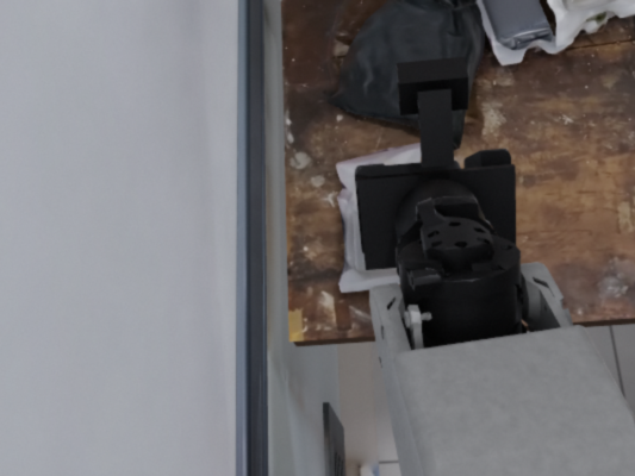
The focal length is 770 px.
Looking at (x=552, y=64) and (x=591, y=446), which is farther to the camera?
(x=552, y=64)

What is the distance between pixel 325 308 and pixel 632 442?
0.35m

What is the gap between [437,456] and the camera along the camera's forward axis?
306 mm

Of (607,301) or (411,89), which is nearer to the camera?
(411,89)

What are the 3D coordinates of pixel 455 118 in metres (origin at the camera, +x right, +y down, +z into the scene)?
(0.118, -0.102, 0.658)

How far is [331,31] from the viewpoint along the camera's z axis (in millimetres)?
740

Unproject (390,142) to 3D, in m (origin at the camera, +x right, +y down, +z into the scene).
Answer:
(0.065, -0.085, 0.687)

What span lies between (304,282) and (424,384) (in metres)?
0.32

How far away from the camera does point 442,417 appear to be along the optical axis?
318mm

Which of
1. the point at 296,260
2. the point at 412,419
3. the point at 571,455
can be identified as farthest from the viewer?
the point at 296,260

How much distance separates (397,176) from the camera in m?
0.50

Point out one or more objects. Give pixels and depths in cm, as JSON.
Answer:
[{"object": "bagged dark bottle", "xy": [518, 25], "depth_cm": 69.1}]

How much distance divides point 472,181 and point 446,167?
0.02 meters

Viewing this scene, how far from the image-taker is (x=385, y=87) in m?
0.67

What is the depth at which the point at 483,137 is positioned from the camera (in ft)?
2.22

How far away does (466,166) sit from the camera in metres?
0.59

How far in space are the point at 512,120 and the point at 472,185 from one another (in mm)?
203

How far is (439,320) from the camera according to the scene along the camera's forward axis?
0.38m
